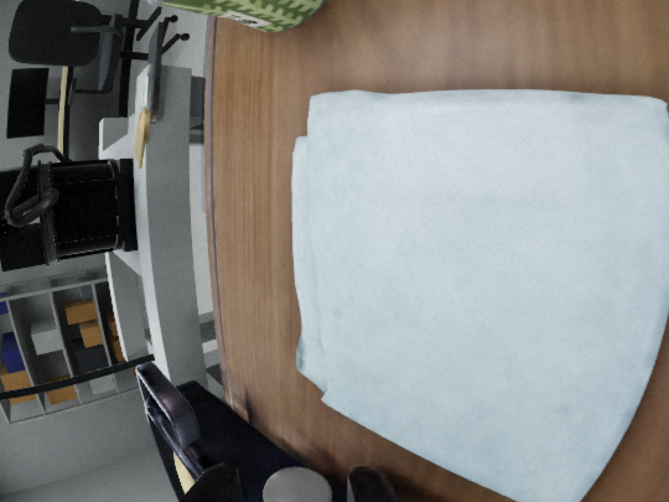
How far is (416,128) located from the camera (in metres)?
0.077

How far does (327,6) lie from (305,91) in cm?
3.3

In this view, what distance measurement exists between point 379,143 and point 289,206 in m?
0.050

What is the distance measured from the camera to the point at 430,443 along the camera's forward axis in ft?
0.275

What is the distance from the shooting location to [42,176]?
0.198 m

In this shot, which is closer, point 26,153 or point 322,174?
point 322,174

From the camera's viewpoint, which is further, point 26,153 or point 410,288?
point 26,153

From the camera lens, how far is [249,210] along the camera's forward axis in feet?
0.464

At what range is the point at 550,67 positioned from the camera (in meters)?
0.057

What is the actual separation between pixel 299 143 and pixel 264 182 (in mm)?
29

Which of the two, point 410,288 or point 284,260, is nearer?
point 410,288

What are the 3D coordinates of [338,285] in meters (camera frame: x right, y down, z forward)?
(0.001, 0.011, 0.102)

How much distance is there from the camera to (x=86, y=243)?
241 millimetres

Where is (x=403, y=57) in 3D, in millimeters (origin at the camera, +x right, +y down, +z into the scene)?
(20, -54, 82)

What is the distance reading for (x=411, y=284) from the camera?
0.085 meters

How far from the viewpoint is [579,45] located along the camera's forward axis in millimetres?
51
